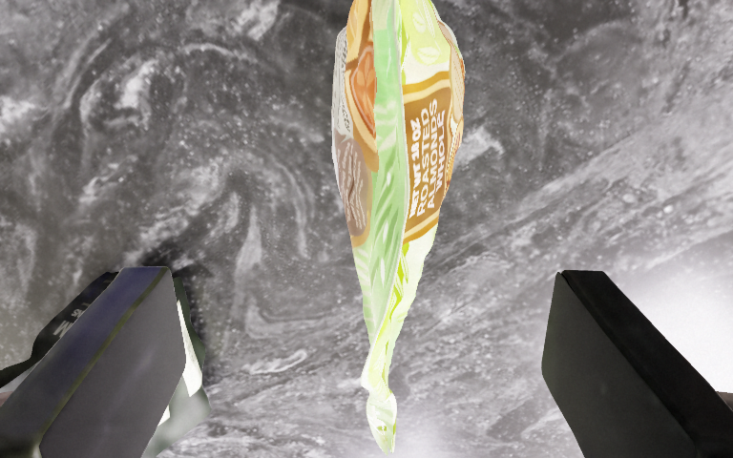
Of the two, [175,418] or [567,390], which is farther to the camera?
[175,418]

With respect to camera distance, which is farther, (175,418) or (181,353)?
(175,418)

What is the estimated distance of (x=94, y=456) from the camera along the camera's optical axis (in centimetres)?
5.8

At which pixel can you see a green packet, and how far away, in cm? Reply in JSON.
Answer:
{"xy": [393, 134], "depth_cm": 11.0}

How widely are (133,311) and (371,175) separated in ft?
0.364

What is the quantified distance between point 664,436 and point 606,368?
0.50 inches

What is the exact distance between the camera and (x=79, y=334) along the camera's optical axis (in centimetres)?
6.3

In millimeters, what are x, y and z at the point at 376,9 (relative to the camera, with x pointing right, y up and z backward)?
(2, 48, -107)

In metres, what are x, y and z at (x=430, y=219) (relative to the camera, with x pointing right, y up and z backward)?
(0.026, 0.004, -0.195)

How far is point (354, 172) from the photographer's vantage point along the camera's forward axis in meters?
0.188

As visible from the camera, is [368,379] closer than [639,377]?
No

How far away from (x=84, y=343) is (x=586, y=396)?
0.068 metres

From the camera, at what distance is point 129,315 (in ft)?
0.219

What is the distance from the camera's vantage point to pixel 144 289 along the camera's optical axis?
0.240 ft

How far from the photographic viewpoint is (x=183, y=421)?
366 mm

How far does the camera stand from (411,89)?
16.1 cm

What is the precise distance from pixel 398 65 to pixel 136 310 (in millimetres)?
60

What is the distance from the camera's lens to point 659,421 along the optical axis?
5.2cm
